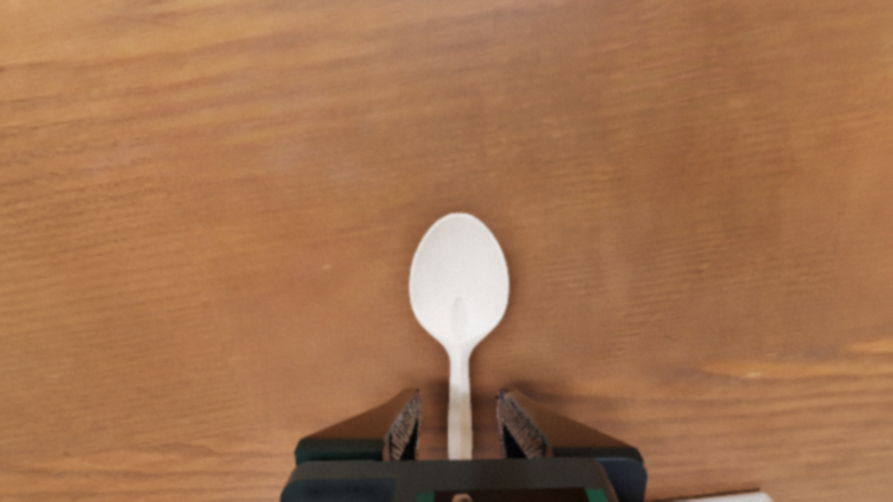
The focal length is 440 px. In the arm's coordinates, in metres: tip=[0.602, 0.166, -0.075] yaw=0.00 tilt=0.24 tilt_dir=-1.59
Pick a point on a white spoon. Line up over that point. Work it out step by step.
White spoon: at (462, 292)
Where the gripper would land: (459, 385)
Error right in the image ≈ 0.001 m
Error up in the image ≈ 0.041 m
Image right, in the arm's axes = (cos(yaw), sin(yaw)) = (cos(0.00), sin(0.00)) = (1.000, 0.000)
Image up, in the arm's axes = (-sin(yaw), cos(yaw)) = (0.000, 1.000)
Move = error right × image right + error up × image up = 0.001 × (1.000, 0.000) + 0.041 × (0.000, 1.000) = (0.001, 0.041) m
Target = tip + move = (0.602, 0.166) + (0.001, 0.041) = (0.603, 0.207) m
Length of the move = √(0.001² + 0.041²) = 0.041 m
Lined up to begin with (within 0.02 m)? 0.041 ≥ 0.02, so no
